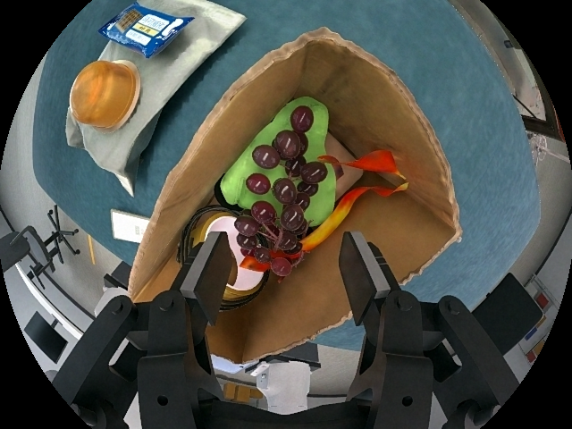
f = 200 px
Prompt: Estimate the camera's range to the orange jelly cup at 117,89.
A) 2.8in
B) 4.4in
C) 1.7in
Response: B

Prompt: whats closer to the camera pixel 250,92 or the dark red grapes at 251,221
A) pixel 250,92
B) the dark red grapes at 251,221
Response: A

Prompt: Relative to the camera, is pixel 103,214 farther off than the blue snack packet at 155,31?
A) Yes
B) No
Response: A

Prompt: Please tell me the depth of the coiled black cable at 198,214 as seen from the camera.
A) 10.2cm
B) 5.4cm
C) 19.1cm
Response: C

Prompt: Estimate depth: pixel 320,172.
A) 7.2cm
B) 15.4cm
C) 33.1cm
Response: B

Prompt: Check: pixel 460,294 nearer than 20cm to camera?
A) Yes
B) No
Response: B

